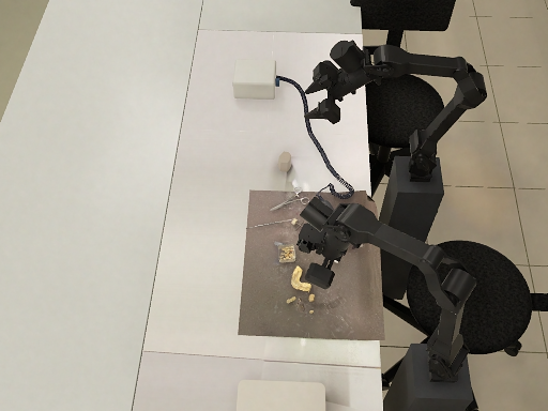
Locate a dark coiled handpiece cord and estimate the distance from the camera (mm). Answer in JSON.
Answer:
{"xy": [329, 166], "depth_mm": 1869}

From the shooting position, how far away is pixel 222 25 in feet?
7.448

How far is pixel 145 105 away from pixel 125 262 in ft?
1.976

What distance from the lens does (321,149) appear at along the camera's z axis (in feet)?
6.272

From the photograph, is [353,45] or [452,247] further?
[452,247]

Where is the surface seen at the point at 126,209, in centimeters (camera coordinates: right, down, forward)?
(-43.7, 1.1, 180.2)

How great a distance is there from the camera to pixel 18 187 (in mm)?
1848

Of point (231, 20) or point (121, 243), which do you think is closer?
point (121, 243)

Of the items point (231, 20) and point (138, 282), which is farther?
point (231, 20)

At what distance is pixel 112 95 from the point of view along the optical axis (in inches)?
81.32

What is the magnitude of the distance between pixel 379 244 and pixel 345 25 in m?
1.264

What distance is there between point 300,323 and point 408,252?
485mm

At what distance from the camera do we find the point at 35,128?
1.982 m

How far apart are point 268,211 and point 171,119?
0.487 metres

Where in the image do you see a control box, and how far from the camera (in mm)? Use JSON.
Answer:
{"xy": [260, 76], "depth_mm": 2007}

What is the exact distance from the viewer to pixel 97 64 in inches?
84.71

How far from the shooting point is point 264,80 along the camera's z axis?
6.548 feet

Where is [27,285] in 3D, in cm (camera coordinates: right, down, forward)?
(-67.6, 21.8, 166.2)

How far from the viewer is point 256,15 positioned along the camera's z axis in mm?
2301

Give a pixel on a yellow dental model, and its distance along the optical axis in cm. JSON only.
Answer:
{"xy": [295, 276], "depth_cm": 164.9}
